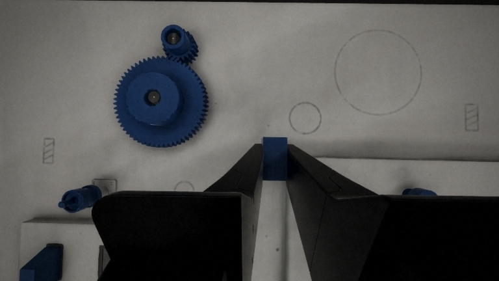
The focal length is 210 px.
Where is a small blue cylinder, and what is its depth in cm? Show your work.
Location: (76, 198)
Endpoints: (76, 188), (82, 209)
Span in the image = √((82 − 76)² + (209 − 188)²) = 22 px
Actual span ≈ 1.3 cm
Distance from the camera = focal length × actual span ÷ span in the image = 210 × 1.3 ÷ 22 = 12.4 cm
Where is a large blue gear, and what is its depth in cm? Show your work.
Location: (175, 108)
Endpoints: (116, 101), (209, 101)
Span in the image = 209 − 116 = 93 px
Actual span ≈ 6.2 cm
Distance from the camera = focal length × actual span ÷ span in the image = 210 × 6.2 ÷ 93 = 14.0 cm
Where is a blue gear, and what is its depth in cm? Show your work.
Location: (184, 47)
Endpoints: (172, 58), (185, 31)
Span in the image = √((185 − 172)² + (58 − 31)²) = 30 px
Actual span ≈ 2.0 cm
Distance from the camera = focal length × actual span ÷ span in the image = 210 × 2.0 ÷ 30 = 14.0 cm
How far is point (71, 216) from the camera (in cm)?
15.0
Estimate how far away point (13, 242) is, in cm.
14.9
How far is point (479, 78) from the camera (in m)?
0.15
